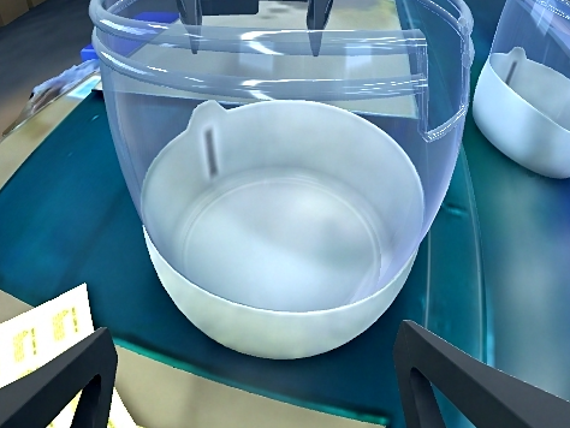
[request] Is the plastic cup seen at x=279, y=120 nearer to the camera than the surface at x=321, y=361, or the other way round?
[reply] the plastic cup seen at x=279, y=120
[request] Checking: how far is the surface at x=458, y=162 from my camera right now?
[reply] 33.4 cm
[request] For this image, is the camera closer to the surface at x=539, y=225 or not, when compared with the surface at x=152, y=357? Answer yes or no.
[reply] no
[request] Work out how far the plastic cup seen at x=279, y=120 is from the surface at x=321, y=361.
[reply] 16.5 cm
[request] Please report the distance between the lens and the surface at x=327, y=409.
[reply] 19.2 cm
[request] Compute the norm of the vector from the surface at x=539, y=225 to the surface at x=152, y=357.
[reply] 34.7 cm
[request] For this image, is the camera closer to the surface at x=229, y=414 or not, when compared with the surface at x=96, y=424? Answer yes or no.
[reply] no
